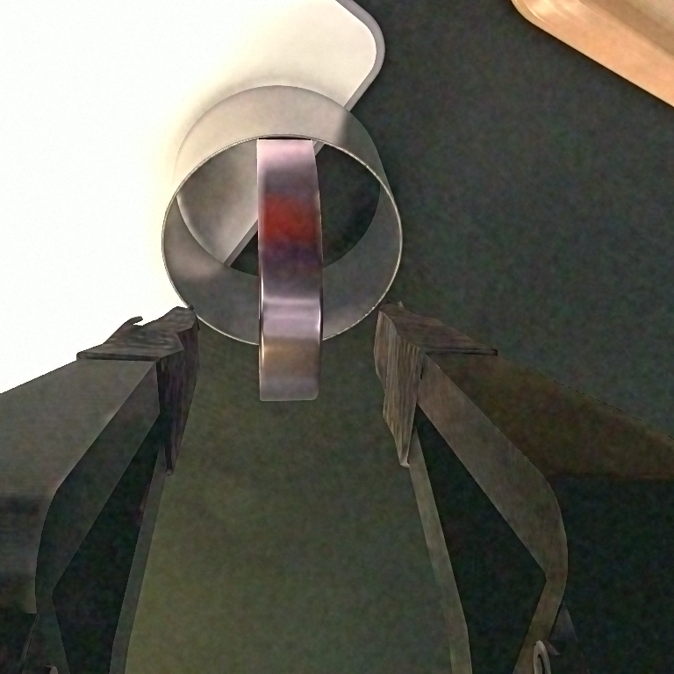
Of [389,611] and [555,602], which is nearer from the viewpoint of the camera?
[555,602]

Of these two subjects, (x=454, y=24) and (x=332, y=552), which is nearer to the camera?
(x=454, y=24)

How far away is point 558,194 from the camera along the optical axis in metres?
0.211

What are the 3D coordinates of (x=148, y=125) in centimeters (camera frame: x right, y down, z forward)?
(-4.7, -5.3, 19.2)

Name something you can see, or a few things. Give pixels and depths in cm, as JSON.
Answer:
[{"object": "metal ring", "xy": [297, 300], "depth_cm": 13.8}]

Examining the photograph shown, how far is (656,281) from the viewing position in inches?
8.92

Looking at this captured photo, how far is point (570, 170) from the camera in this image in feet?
0.680

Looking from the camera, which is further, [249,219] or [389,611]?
[389,611]

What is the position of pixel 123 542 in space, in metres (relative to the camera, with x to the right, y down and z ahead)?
(-0.030, 0.029, 0.109)

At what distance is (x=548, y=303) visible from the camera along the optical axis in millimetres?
229

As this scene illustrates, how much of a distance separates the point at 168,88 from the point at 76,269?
5.8cm

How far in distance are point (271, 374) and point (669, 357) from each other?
152mm

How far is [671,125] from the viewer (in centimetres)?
20.1

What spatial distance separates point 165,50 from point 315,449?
0.441ft

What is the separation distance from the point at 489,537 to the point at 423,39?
0.127 m

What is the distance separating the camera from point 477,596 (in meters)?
0.107

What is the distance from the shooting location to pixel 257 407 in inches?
9.74

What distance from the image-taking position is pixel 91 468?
0.084m
